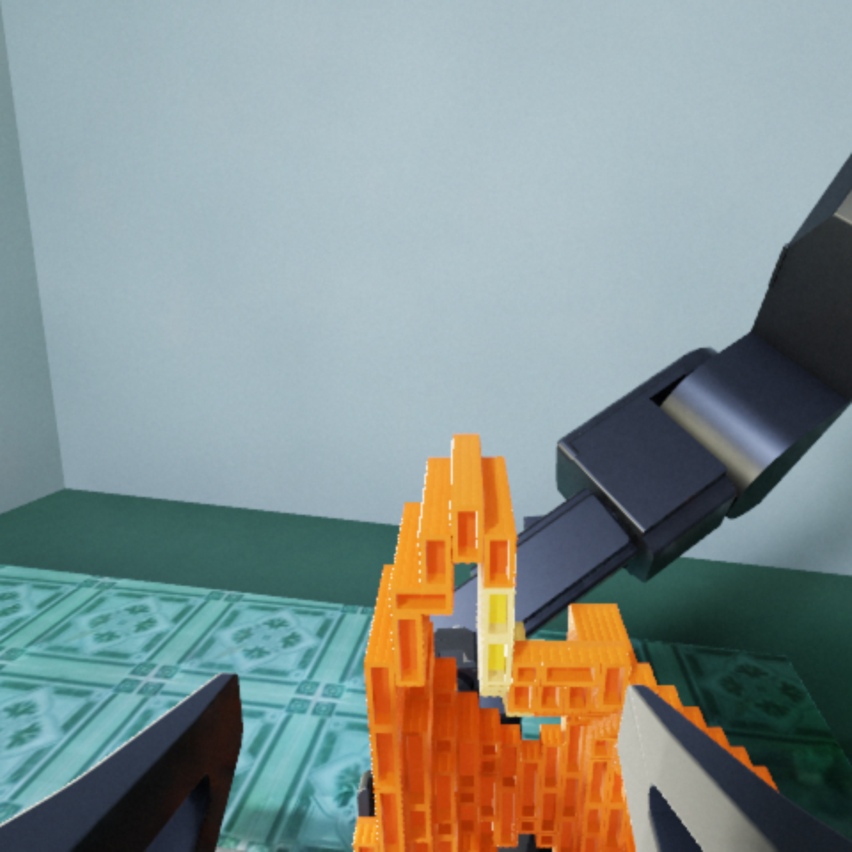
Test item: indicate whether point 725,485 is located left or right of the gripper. right
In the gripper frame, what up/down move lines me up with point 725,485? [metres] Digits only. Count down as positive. 0.103
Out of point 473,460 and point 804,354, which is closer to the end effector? point 473,460
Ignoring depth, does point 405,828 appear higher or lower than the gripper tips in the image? lower
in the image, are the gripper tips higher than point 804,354 no
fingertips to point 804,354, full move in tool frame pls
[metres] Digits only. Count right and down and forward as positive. 0.257, 0.022, 0.340
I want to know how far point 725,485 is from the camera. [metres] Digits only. 0.419
